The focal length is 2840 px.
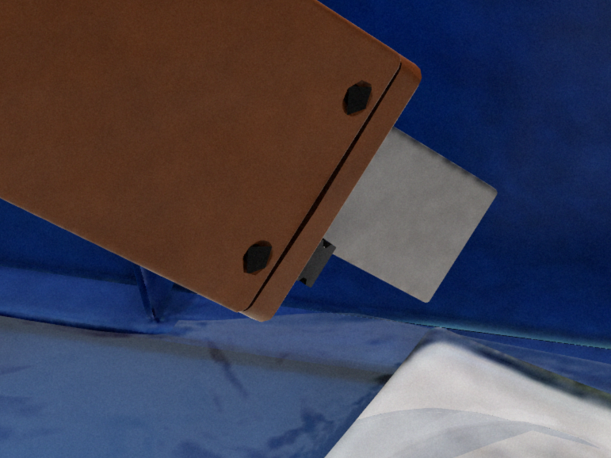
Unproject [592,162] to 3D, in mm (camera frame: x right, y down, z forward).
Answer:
(71, -17, 705)

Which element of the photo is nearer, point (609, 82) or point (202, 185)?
point (202, 185)

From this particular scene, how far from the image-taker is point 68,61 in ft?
1.192

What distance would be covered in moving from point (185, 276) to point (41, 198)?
0.105 ft

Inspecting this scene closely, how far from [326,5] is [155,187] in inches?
12.71

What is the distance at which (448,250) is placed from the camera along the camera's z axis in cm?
50.0

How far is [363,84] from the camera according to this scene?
402 mm

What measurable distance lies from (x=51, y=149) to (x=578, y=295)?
15.17 inches

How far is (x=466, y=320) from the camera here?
29.95 inches

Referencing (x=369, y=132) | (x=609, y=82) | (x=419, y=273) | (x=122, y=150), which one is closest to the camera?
(x=122, y=150)

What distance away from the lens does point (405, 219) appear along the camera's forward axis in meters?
0.488

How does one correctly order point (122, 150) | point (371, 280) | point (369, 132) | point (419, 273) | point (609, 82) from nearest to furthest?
point (122, 150), point (369, 132), point (419, 273), point (609, 82), point (371, 280)

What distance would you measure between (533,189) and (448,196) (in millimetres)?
228

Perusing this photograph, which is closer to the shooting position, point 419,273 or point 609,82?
point 419,273

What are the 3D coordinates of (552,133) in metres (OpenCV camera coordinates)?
(0.061, -0.024, 0.703)

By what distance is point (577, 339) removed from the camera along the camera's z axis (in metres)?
0.753

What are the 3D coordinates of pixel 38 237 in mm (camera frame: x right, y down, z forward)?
(-75, 2, 800)

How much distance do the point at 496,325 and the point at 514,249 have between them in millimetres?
31

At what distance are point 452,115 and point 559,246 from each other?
47 millimetres

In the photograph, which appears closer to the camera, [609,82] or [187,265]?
[187,265]

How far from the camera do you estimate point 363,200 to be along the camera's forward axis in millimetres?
478

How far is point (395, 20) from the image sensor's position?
0.697 metres

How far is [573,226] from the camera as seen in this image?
2.369ft
